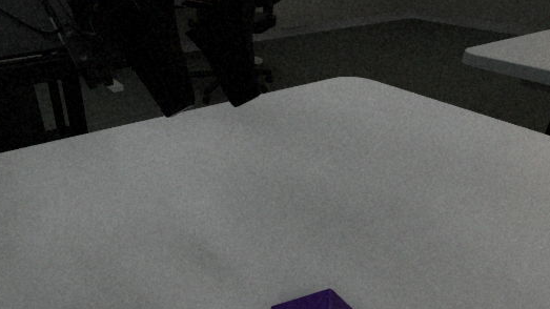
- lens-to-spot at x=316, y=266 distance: 28.4cm
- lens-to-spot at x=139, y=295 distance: 23.9cm
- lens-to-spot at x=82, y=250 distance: 26.2cm
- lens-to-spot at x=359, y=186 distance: 37.7cm
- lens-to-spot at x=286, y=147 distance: 42.7cm
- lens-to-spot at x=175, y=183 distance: 34.7cm
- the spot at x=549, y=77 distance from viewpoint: 75.2cm
